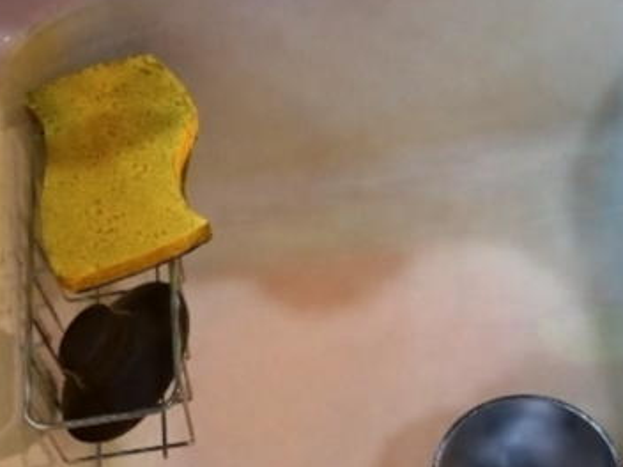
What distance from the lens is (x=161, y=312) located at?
636 mm

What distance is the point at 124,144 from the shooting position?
0.663m

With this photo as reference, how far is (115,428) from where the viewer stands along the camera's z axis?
2.030ft

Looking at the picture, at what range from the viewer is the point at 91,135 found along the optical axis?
66.8 cm

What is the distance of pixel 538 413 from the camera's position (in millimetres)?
686

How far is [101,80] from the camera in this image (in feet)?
2.264

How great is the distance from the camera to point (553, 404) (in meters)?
0.677

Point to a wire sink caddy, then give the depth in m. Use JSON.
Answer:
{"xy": [32, 423], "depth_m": 0.588}

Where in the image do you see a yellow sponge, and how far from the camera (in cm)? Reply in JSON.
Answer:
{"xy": [96, 142], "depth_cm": 66.5}
